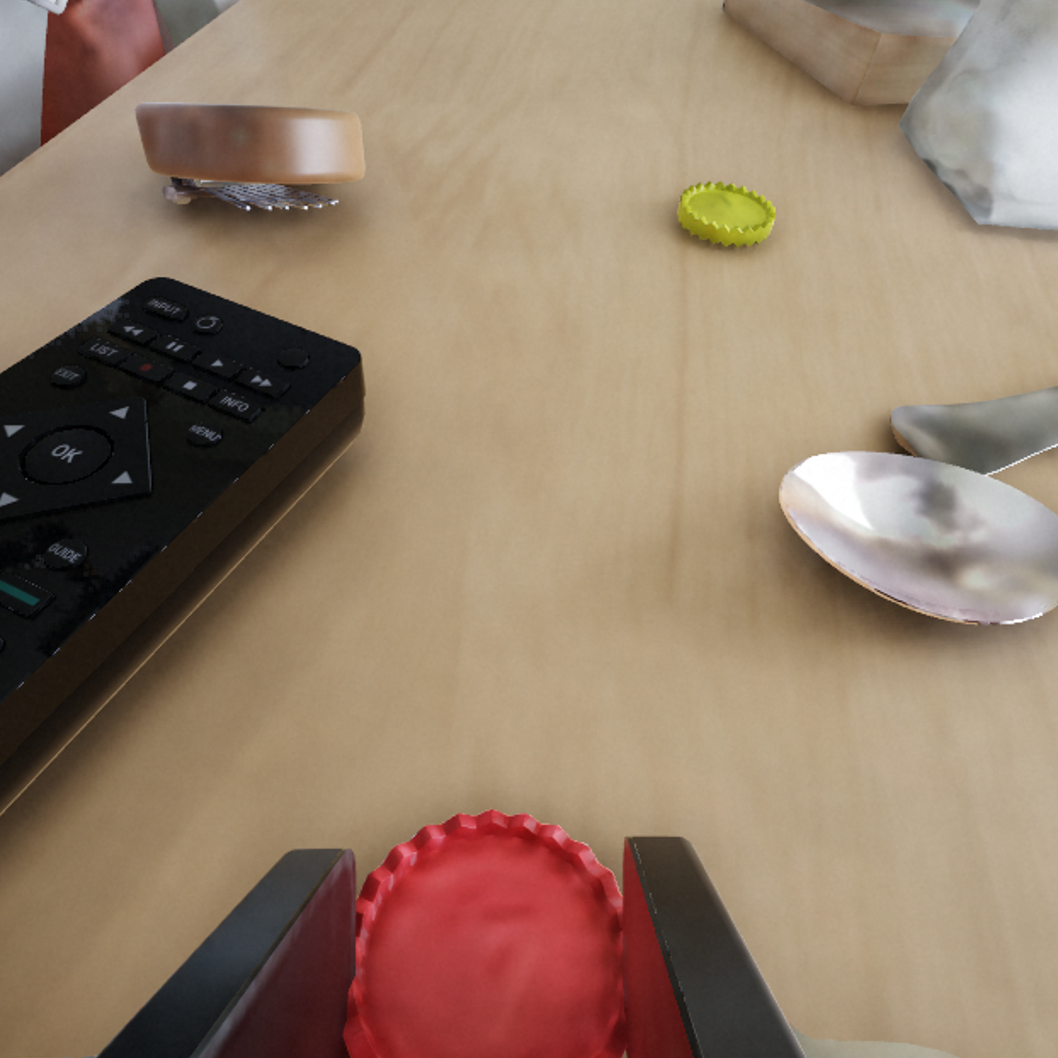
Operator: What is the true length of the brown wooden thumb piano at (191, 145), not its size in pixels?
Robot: 6.2 centimetres
